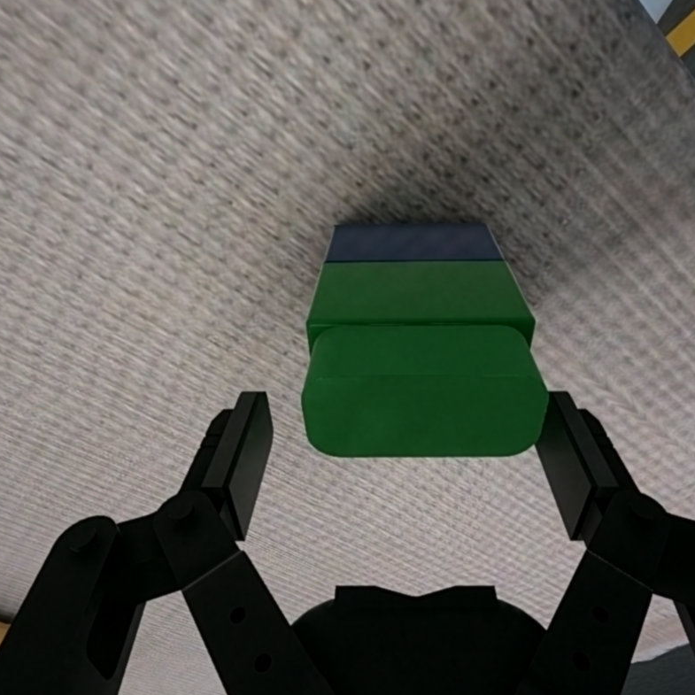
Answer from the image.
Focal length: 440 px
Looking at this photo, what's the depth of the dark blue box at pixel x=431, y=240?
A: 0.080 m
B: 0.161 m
B
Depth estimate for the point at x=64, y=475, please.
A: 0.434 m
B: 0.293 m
B
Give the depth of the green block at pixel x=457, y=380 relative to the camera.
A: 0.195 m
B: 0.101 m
B
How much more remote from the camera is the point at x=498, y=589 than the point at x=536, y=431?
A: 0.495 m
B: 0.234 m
B
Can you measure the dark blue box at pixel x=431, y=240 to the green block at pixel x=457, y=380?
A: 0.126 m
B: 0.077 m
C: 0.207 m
B
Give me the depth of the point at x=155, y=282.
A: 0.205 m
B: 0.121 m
A
